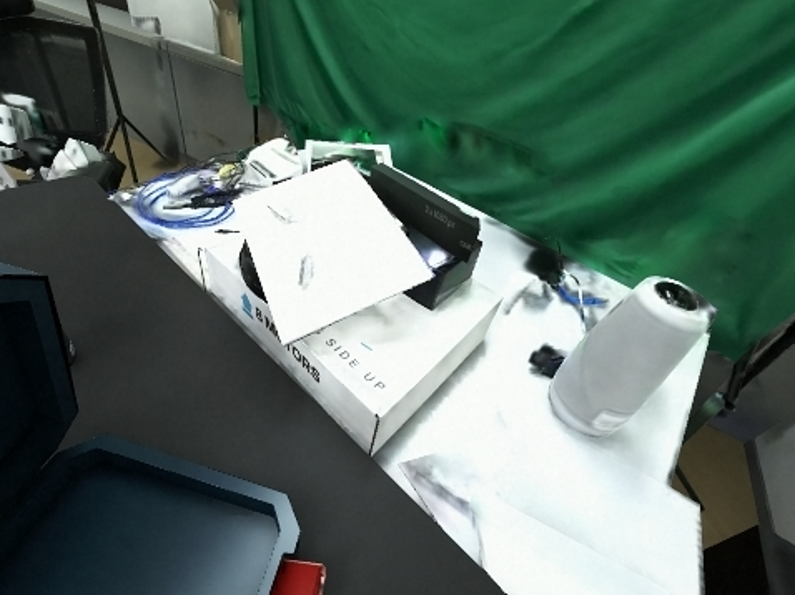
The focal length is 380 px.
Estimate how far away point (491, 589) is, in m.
0.40
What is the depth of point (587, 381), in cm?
53.9
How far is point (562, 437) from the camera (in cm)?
57.9
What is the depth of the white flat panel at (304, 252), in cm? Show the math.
Actual size ≈ 21.3 cm
Edges: (258, 274), (389, 213)
Size in pixels = √((389 − 258)² + (274 − 213)²) = 145 px
Distance from the camera = focal length × actual size ÷ size in pixels = 380 × 21.3 ÷ 145 = 55.8 cm
